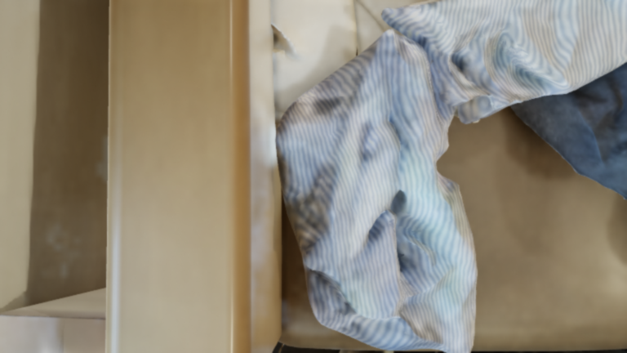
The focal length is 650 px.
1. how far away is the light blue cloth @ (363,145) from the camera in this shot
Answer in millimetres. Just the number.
582
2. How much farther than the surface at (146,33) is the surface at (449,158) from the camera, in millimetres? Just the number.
233
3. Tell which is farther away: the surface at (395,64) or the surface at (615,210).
surface at (615,210)
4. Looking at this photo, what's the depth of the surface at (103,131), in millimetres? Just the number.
798
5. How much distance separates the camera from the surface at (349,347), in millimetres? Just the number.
726
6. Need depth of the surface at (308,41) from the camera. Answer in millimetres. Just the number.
654
